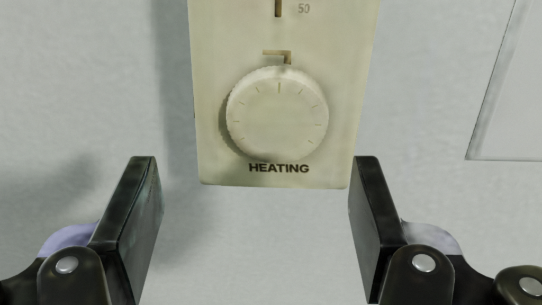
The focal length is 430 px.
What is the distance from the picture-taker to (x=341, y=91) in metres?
0.17

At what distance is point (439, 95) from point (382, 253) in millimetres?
143

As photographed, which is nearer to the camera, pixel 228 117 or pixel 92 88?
pixel 228 117

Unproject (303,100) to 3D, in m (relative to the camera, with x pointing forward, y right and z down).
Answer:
(0.163, 0.012, -0.020)

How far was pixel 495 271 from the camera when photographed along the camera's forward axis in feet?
0.93

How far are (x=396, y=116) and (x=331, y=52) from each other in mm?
76

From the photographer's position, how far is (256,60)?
0.16 m

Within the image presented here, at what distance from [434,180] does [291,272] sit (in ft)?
0.36

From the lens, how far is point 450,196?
249 mm

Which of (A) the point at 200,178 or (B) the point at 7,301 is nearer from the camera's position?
(B) the point at 7,301

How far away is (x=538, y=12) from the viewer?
18.6cm

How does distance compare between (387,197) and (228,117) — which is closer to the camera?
(387,197)

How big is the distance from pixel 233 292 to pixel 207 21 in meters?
0.21

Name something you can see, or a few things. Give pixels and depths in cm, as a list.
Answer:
- thermostat knob [271,110]: 16.5 cm

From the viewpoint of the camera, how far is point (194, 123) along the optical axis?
8.84 inches

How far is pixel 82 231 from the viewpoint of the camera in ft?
0.33

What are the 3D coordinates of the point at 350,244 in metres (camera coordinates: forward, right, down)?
(0.272, 0.051, 0.059)

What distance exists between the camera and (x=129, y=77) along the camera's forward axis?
0.691 ft
